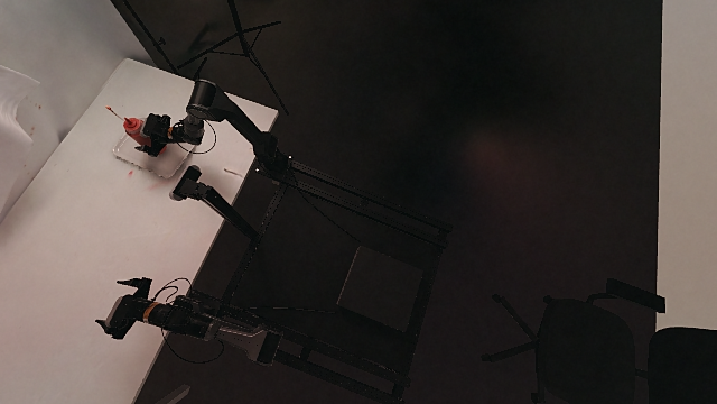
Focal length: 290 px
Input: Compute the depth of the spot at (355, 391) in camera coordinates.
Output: ~99.2 cm
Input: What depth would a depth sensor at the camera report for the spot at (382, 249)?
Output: ~117.4 cm
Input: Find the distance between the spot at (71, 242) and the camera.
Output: ~102.9 cm
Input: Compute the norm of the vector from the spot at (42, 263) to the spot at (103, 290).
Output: ~23.0 cm
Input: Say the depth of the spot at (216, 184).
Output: ~115.8 cm
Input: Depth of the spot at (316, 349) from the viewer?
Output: ~101.4 cm
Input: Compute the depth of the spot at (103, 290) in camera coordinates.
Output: ~99.9 cm
